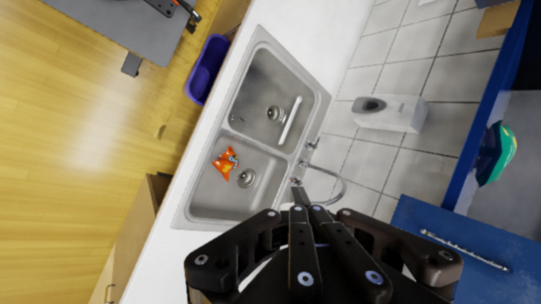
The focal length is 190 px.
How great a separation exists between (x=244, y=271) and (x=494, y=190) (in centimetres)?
78.0

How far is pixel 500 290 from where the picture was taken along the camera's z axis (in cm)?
26.1

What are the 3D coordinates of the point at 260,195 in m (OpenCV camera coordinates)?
(-0.053, 0.242, 1.042)

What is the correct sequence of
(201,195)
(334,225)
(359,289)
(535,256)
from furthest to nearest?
(201,195)
(535,256)
(334,225)
(359,289)

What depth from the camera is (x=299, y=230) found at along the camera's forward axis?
9.3 cm

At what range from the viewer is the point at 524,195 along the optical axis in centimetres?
47.6

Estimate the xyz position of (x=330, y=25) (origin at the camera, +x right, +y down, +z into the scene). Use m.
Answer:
(0.300, -0.628, 0.917)

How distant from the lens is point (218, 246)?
0.089 meters

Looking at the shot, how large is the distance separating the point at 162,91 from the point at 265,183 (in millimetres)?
966

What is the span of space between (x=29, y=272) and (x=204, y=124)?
4.915 ft

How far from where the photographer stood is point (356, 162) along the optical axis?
85.5 centimetres

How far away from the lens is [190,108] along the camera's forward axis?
1436 mm

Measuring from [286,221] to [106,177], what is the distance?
1555 mm

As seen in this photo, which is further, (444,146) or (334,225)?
(444,146)

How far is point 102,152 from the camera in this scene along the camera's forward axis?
1201 millimetres

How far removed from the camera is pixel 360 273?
69mm

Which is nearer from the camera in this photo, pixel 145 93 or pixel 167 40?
pixel 167 40
